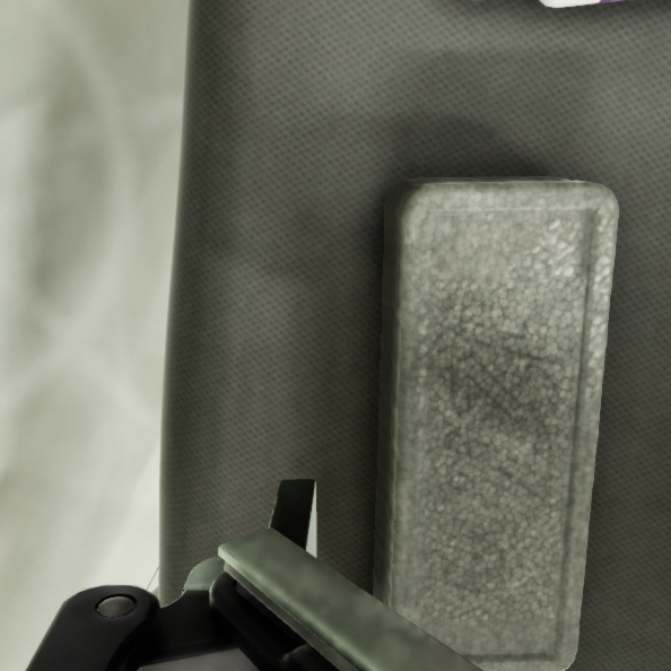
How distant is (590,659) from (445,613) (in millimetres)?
66

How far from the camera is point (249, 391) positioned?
0.21 meters

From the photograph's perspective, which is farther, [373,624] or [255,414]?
[255,414]

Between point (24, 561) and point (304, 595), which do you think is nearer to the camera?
point (304, 595)

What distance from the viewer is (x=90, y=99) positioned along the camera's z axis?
0.32 m

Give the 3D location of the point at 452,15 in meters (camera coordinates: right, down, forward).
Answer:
(0.029, -0.081, 0.195)

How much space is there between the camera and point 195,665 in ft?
0.35

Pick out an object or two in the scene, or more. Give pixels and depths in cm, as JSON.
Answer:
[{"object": "gray eraser block", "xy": [517, 382], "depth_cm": 18.6}]

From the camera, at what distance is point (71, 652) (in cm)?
9.9

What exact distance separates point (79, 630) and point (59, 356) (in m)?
0.29

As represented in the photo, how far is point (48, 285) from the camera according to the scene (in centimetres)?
33.2

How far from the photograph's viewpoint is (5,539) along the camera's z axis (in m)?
0.37

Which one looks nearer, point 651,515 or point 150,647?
point 150,647

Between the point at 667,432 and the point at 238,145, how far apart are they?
0.464 ft

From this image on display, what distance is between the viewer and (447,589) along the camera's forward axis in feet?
0.65

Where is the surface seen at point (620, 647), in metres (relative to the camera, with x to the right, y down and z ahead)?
(0.085, 0.093, 0.235)

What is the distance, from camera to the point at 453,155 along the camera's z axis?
20.1 cm

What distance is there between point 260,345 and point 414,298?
51mm
